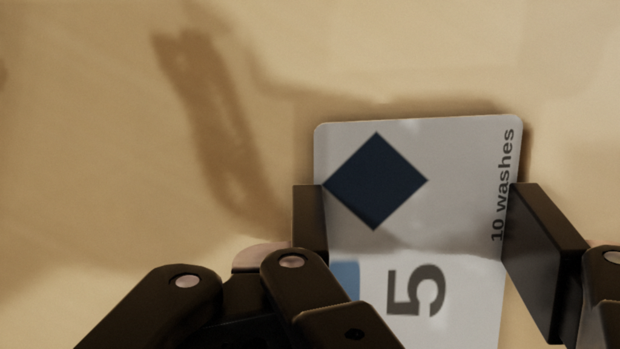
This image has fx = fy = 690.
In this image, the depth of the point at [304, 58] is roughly 6.4 in.
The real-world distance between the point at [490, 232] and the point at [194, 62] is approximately 3.3 in.
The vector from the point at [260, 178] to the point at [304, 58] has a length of 1.3 in.
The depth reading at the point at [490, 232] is 6.7 in.
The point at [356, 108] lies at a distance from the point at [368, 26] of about 0.8 in.
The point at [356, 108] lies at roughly 6.6 in from the camera.
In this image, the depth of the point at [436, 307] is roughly 7.0 in.
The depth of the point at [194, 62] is 6.4 in.
